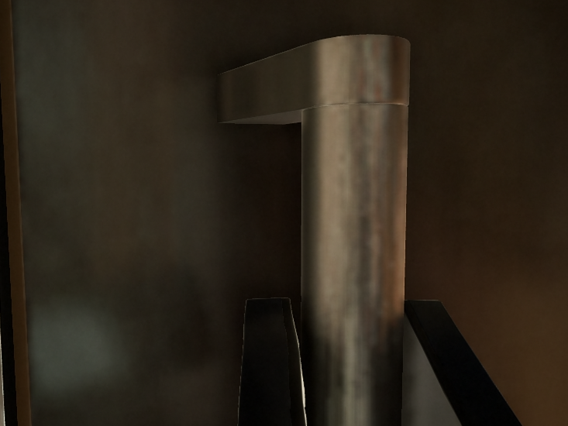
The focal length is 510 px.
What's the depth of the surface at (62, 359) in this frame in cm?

7.8

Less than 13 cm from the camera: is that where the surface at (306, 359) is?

yes

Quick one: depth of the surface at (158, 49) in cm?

8.4

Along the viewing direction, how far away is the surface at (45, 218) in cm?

7.5

